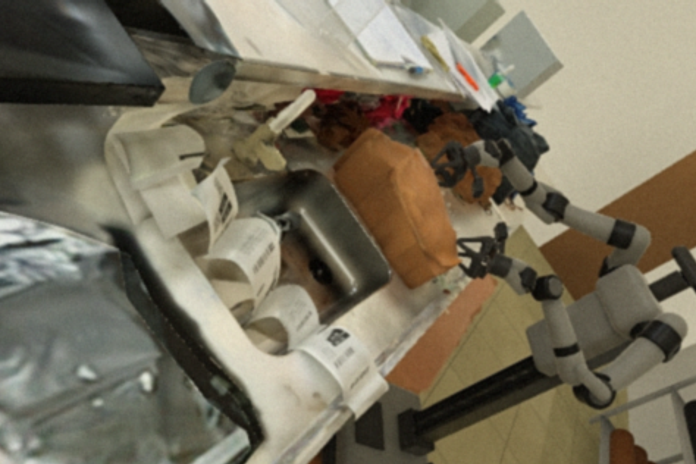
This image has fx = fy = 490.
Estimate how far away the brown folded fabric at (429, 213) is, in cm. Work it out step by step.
Real size ≈ 27.3 cm
Opposite edges: (406, 155), (451, 265)
Size in the image = sqrt((451 - 406)^2 + (265 - 155)^2) = 119 px
Depth = focal length * real size / size in the image = 490 * 27.3 / 119 = 112.4 cm
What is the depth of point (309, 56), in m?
0.76
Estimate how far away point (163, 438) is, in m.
0.51
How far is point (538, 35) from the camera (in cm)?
214.8
